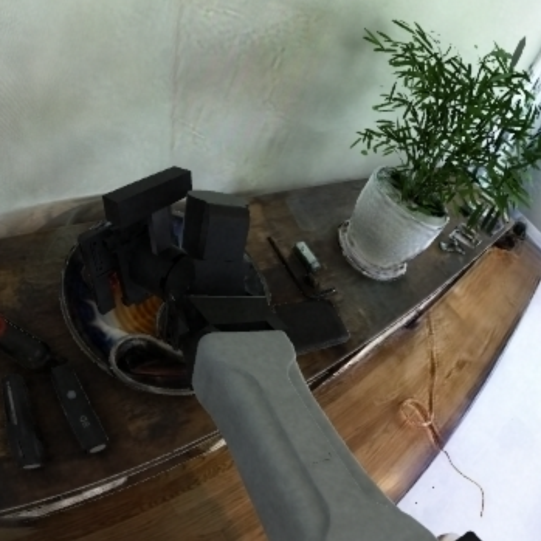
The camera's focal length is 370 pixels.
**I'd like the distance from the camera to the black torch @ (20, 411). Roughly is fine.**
31 centimeters.

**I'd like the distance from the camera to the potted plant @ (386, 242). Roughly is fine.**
63 centimeters.

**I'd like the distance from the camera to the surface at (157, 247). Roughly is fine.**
35 centimeters.

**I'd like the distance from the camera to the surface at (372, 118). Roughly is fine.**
78 centimeters.

